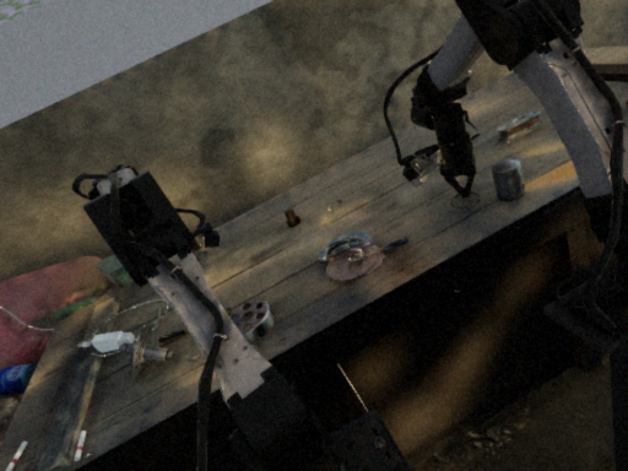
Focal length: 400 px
The real-world length of the grey piston near <510, 178> comes to approximately 8.2 cm.
Looking through the camera, the white charger near <118, 340> is about 88.0 cm away.
